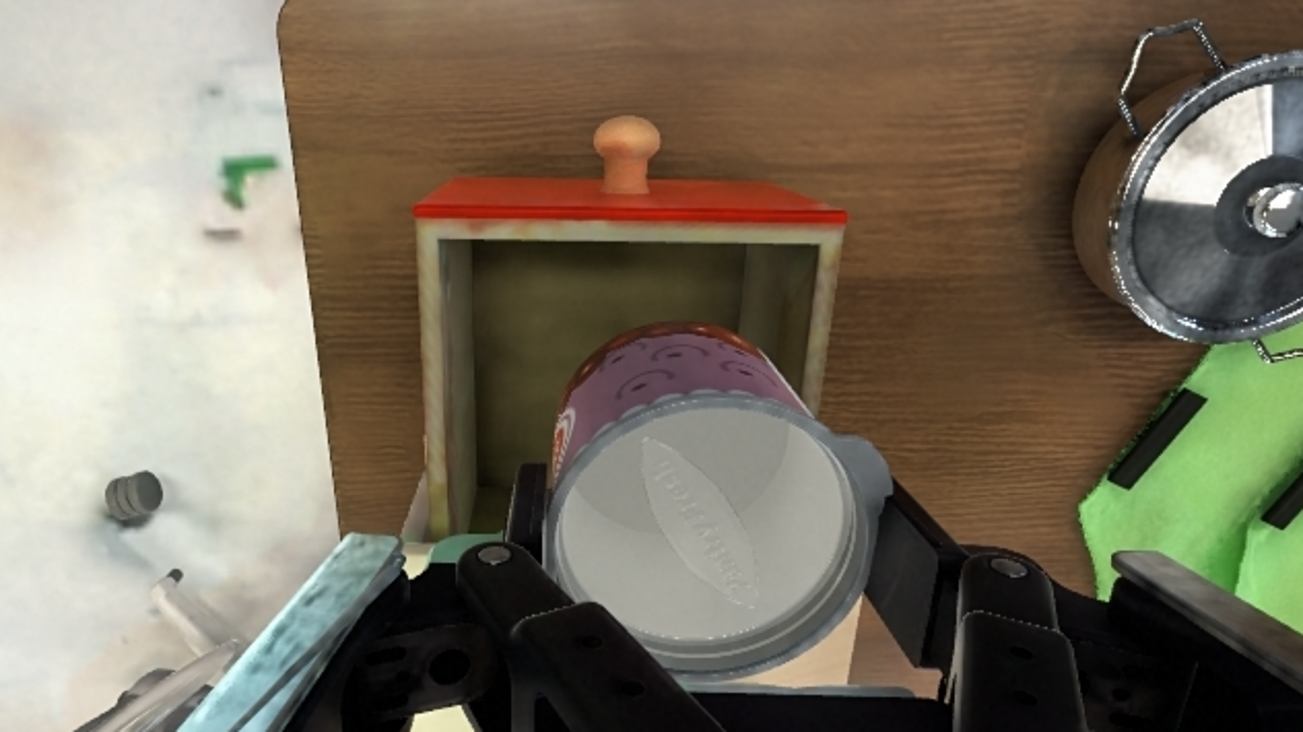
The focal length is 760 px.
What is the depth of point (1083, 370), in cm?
31.8
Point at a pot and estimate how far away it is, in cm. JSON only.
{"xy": [1108, 180], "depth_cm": 27.3}
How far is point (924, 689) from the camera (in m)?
0.38
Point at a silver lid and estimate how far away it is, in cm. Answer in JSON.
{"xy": [1242, 248], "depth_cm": 26.5}
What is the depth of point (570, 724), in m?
0.08
